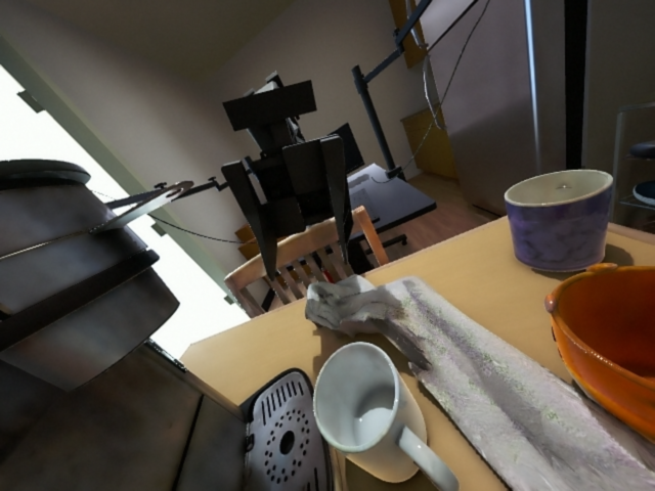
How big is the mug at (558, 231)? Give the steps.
Actual span ≈ 12.0 cm
Opposite edges: (558, 171), (558, 271)
Apparent span = 271 - 171 = 100 px
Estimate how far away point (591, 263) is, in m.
0.213
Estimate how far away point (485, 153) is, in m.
1.172
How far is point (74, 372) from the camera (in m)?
0.098
